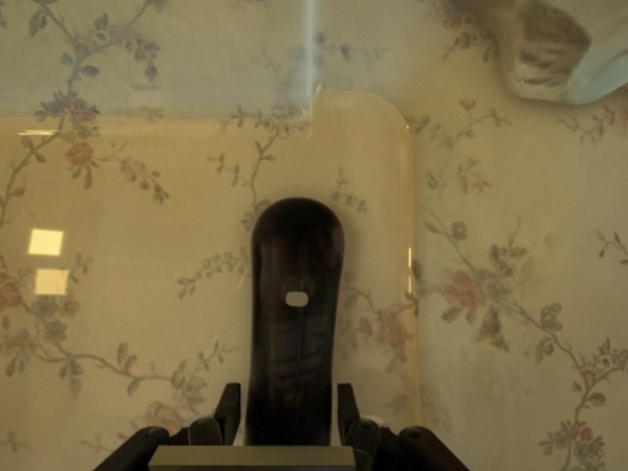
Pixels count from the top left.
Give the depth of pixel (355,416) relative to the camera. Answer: Around 16.1 centimeters.
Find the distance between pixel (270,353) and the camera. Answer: 18.2 centimeters from the camera.
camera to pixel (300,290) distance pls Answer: About 18.3 centimeters from the camera.
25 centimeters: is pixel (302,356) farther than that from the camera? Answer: No.
